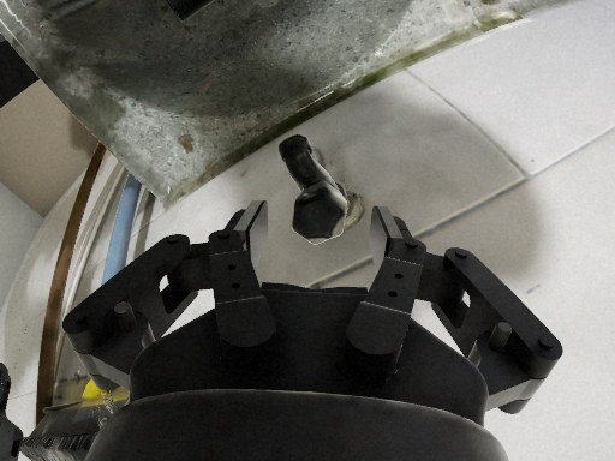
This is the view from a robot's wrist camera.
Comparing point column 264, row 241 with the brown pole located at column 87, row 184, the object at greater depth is the brown pole located at column 87, row 184.
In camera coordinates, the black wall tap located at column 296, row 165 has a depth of 7 in.
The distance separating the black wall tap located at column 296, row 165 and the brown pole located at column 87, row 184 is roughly 21 in.
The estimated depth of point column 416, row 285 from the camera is 3 in.
